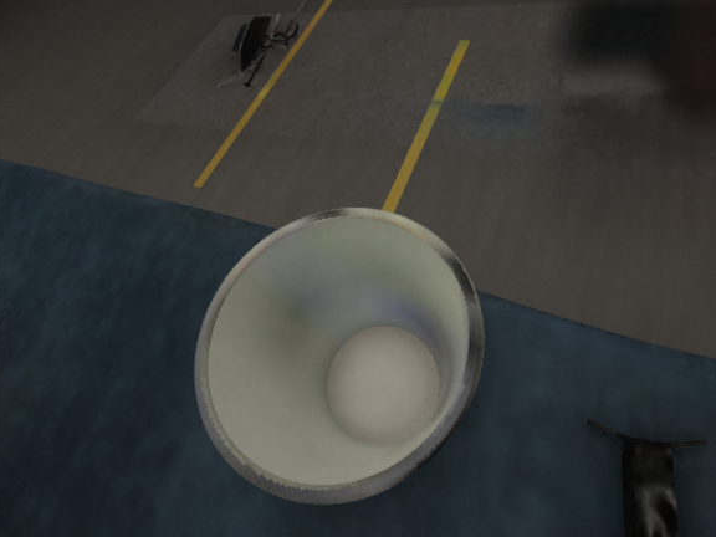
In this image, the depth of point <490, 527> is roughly 12.7 cm.
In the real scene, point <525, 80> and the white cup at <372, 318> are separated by 145.5 cm, point to point.
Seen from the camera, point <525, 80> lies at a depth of 126.5 cm.
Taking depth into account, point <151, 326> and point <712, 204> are 127.3 cm apart.
